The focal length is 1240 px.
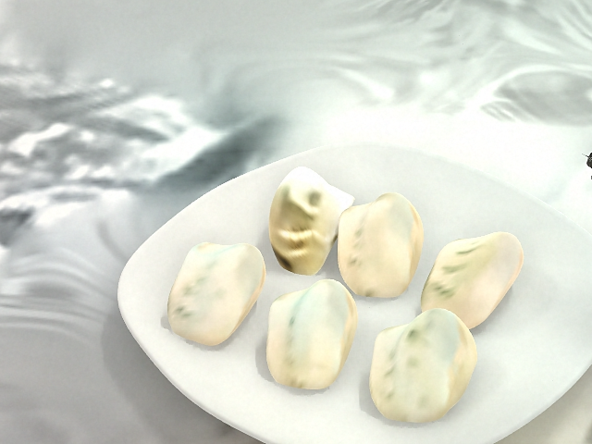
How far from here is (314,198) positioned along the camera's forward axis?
1.729 feet

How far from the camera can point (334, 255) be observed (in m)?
0.534

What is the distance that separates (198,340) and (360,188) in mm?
122

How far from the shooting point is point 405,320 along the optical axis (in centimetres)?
49.9

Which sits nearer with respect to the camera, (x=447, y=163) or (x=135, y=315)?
(x=135, y=315)

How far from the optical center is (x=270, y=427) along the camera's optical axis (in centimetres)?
43.7

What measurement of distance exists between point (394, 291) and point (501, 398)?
0.246ft

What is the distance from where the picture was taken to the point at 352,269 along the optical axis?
0.511 metres

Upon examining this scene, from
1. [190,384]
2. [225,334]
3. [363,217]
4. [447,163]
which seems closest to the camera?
[190,384]

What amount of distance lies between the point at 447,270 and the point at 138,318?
12.4 centimetres

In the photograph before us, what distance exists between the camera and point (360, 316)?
502mm

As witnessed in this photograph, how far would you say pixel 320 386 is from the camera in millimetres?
468

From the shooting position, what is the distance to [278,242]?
0.522 metres

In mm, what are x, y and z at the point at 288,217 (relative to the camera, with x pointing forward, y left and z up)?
(520, 3, 2)

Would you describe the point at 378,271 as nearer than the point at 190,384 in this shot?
No

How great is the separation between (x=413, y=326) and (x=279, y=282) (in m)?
0.084

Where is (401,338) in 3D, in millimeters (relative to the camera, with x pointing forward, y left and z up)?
(453, -39, -42)
